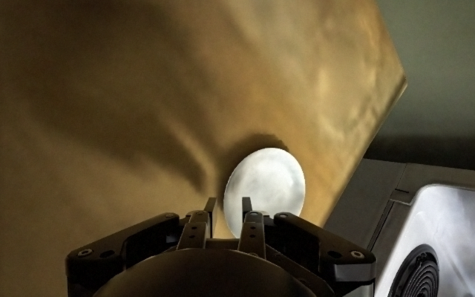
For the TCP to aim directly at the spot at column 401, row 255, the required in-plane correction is 0.330 m right and 0.167 m down.
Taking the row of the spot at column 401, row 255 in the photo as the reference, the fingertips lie above it.
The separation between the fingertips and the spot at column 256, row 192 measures 0.050 m.
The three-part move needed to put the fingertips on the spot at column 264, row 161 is 0.036 m right, 0.039 m up and 0.040 m forward.
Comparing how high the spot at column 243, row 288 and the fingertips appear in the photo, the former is lower.
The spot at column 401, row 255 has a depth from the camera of 0.404 m.
